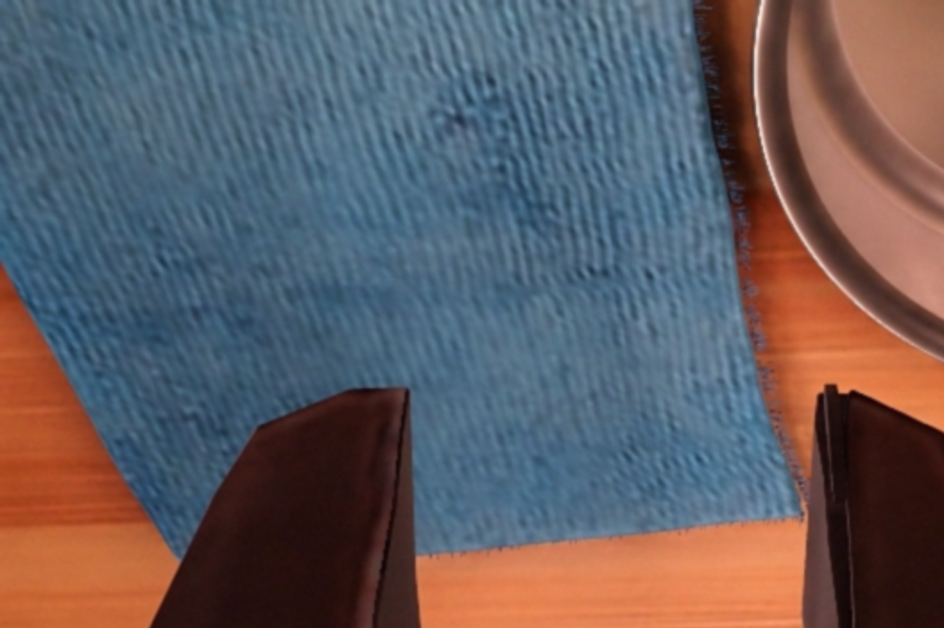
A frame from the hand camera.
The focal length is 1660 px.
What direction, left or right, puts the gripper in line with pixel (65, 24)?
left
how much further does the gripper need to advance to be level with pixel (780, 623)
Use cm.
9
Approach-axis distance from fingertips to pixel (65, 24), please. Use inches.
4
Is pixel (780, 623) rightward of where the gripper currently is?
Yes
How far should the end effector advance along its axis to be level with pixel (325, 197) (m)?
0.09
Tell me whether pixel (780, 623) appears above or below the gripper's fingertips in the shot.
Below
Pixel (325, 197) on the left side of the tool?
Yes
